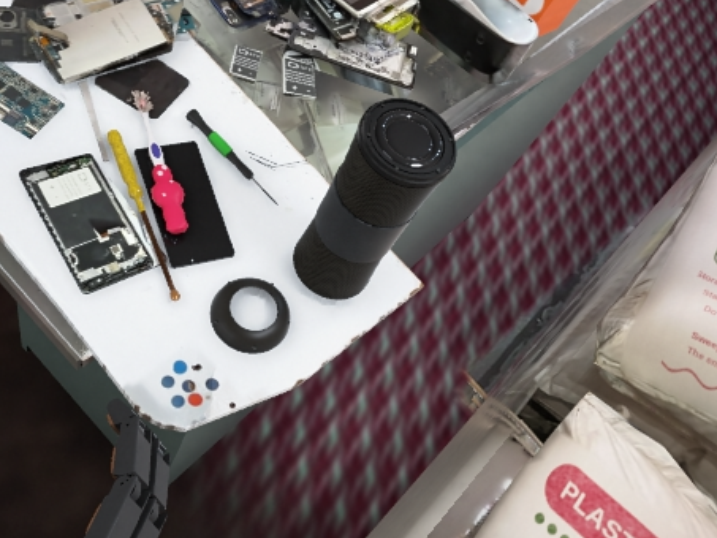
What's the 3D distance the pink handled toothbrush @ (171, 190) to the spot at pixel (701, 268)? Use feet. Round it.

4 feet

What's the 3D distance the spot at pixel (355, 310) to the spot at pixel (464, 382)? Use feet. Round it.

5 feet

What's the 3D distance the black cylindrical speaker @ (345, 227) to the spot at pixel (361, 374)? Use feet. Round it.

5 feet

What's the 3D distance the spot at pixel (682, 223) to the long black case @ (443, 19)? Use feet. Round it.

3 feet

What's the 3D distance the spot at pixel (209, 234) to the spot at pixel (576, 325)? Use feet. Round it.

4 feet

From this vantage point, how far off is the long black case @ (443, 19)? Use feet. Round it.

3 feet

